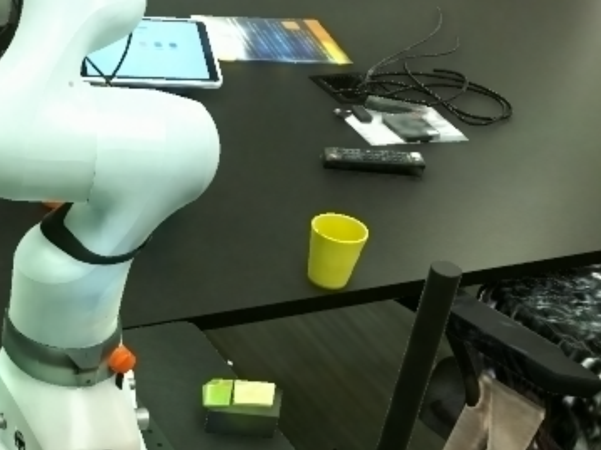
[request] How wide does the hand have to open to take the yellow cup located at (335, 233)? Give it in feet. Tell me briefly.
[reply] 0.2 feet or so.
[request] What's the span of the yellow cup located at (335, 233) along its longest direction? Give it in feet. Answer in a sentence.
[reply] That's around 0.3 feet.
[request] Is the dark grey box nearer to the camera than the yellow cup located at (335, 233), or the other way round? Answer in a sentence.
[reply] The dark grey box is nearer the lens.
